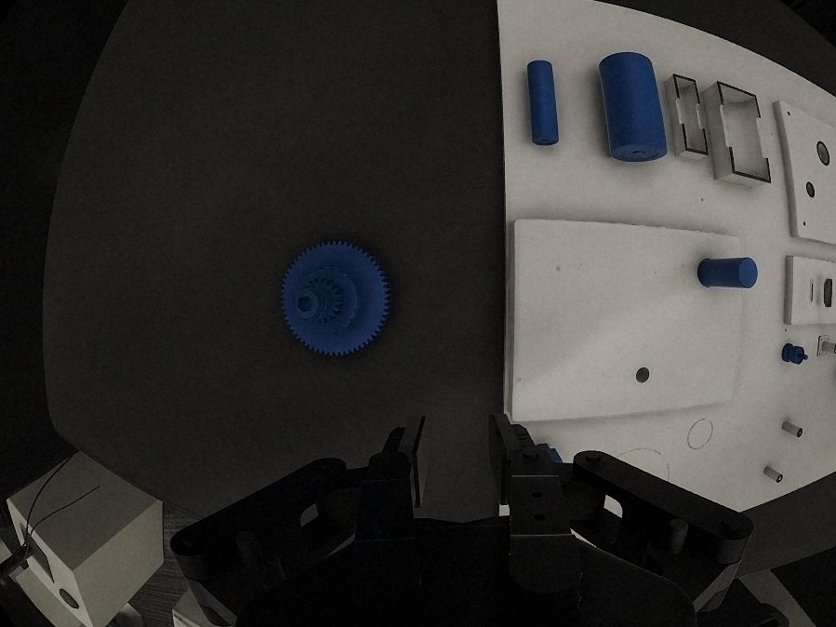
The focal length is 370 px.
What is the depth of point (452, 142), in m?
0.20
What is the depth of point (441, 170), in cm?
19.7
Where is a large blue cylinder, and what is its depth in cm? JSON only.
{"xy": [625, 77], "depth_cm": 15.8}
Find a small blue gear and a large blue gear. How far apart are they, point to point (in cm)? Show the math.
Small blue gear: pixel (332, 310), depth ≈ 17.2 cm
Large blue gear: pixel (348, 265), depth ≈ 19.1 cm
Offset in the image plane ≈ 2.4 cm
Depth offset = 19.1 - 17.2 = 1.9 cm
Straight-line distance = sqrt(offset in the image plane^2 + depth offset^2) = sqrt(2.4^2 + 1.9^2) = 3.1 cm
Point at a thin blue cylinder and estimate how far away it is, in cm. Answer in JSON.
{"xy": [544, 92], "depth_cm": 17.3}
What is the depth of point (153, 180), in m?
0.19
